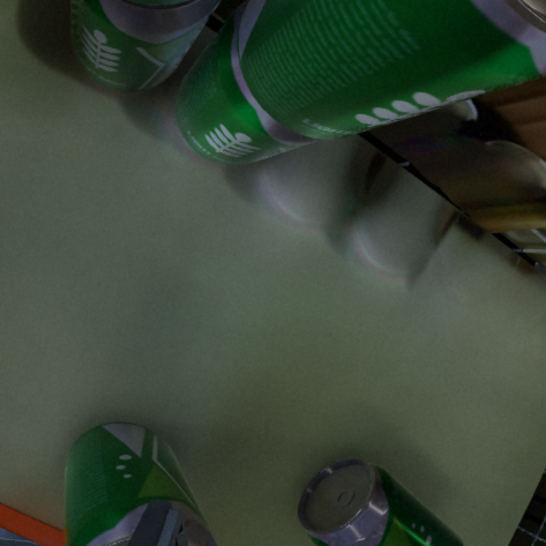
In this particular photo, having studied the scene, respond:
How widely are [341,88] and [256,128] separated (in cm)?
6.8

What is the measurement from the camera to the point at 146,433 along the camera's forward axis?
0.263 metres

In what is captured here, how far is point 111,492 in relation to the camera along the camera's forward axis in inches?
7.64

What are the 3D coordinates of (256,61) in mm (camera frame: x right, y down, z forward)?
(-6, -62, 147)

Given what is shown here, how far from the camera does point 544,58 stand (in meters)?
0.084

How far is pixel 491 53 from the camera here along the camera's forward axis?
84 millimetres

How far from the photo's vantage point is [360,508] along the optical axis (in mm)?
269

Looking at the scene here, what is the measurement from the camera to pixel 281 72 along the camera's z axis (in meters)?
0.138

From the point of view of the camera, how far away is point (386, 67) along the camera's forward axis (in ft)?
0.341

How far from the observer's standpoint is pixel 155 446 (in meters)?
0.251

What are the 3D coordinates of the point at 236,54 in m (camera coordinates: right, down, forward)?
(-0.014, -0.075, 0.172)

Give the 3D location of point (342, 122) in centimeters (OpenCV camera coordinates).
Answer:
(2.0, -4.3, 14.7)

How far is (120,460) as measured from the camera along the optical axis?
222mm
